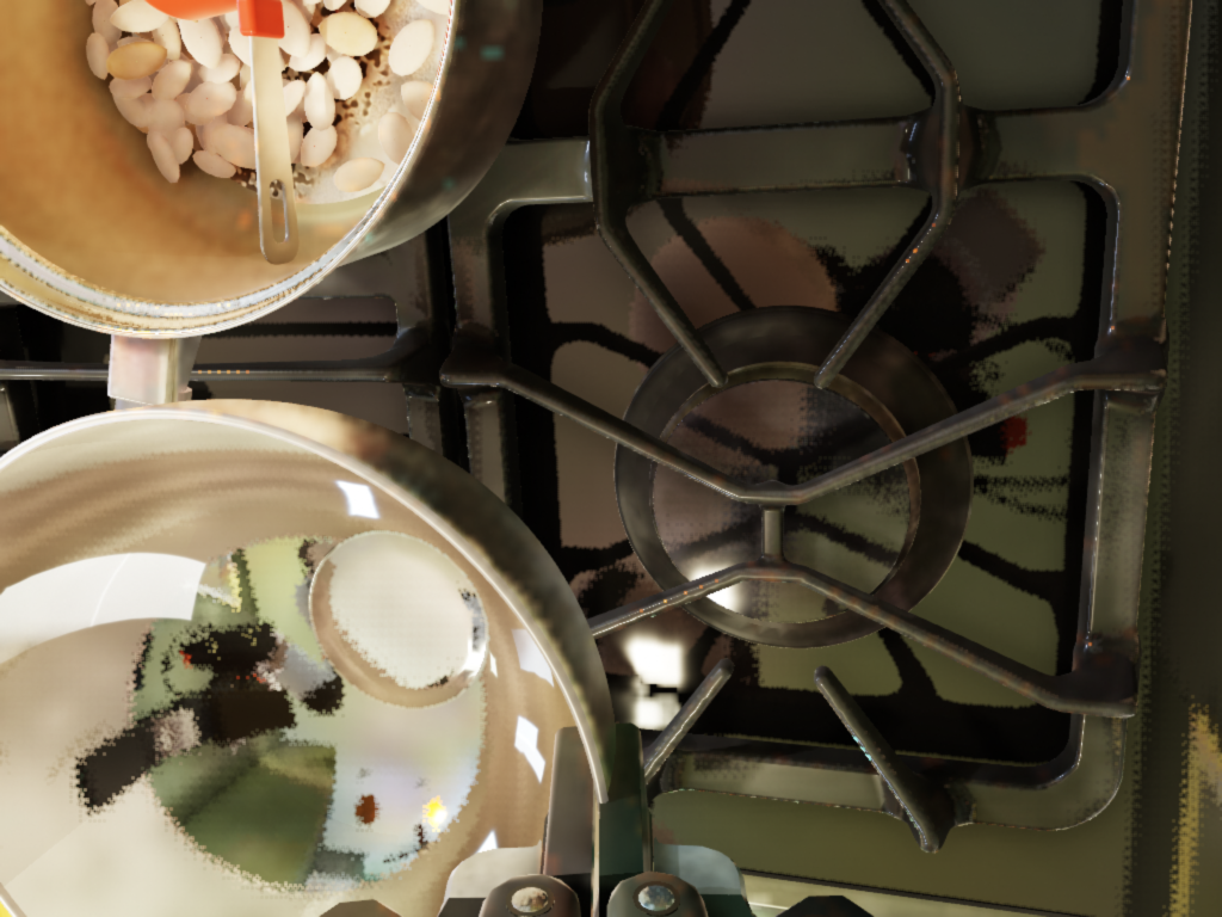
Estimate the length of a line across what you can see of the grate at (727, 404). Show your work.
True span ≈ 22.6 cm
Endpoints: (443, 386), (1153, 432)
Span in the image = √((1153 − 443)² + (432 − 386)²) = 711 px
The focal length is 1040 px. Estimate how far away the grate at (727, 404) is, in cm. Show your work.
Depth = focal length × true span / span in the image = 1040 × 22.6 / 711 = 33.1 cm
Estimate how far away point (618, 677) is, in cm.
41.8
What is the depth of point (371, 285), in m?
0.370
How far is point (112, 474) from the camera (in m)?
0.183
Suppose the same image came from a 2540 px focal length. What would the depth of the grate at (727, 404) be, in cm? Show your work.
Depth = focal length × true span / span in the image = 2540 × 22.6 / 711 = 80.7 cm
